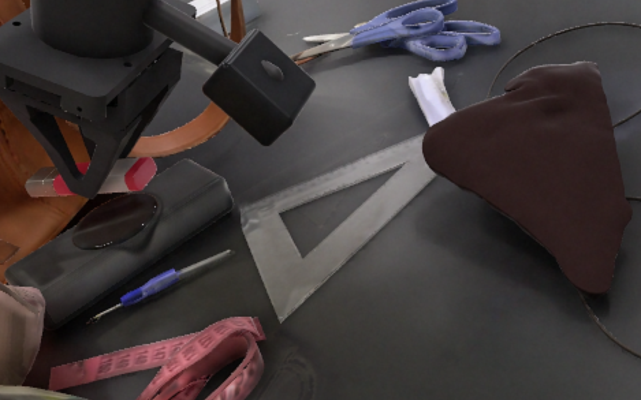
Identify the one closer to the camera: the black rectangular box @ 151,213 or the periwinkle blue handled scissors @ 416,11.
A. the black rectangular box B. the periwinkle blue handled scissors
A
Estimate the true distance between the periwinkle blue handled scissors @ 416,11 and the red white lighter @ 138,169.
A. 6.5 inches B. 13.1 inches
B
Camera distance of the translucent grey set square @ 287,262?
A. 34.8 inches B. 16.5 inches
B
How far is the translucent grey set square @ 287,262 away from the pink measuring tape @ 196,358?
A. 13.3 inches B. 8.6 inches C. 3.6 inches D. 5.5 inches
C
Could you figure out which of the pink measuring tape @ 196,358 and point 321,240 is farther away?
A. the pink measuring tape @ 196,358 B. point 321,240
B
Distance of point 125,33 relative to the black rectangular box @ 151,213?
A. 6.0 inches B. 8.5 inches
A
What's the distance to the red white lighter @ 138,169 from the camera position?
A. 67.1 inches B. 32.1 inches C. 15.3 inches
C
